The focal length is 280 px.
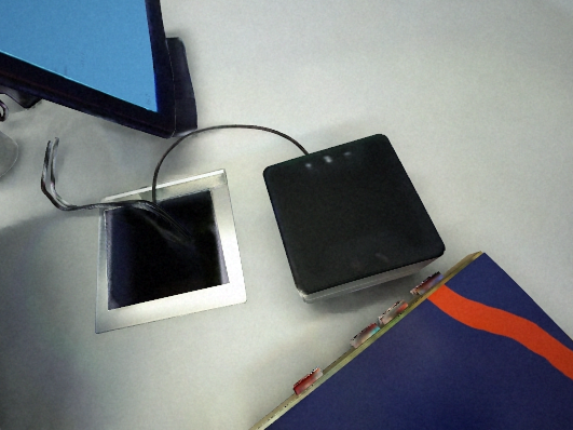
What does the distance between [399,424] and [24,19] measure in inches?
17.07

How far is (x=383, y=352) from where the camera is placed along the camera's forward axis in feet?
0.715

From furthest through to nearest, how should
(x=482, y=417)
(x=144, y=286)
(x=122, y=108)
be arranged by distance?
(x=144, y=286)
(x=122, y=108)
(x=482, y=417)

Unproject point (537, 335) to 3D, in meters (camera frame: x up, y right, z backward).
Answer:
(-0.086, 0.179, -0.219)

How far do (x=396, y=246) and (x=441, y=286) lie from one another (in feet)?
0.165

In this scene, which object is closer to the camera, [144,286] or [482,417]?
[482,417]

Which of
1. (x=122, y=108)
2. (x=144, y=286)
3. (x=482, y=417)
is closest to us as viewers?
(x=482, y=417)

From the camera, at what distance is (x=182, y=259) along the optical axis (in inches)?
11.80

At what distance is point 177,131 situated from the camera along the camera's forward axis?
0.360 metres

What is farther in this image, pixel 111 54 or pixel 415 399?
pixel 111 54

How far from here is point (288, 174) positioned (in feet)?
0.821

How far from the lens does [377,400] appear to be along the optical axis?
0.680 ft

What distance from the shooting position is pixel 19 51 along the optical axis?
20.8 centimetres

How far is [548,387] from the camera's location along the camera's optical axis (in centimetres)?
20.8

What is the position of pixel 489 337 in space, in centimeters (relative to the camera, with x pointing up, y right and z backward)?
(-8.9, 14.6, -21.9)

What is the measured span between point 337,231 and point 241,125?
20.4 centimetres

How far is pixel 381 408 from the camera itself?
8.09 inches

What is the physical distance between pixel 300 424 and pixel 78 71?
13.52 inches

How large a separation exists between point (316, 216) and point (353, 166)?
0.056m

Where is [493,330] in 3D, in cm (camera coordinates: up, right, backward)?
(-8.4, 15.0, -22.0)

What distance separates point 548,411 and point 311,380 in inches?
6.11

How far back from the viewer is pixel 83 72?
244 millimetres
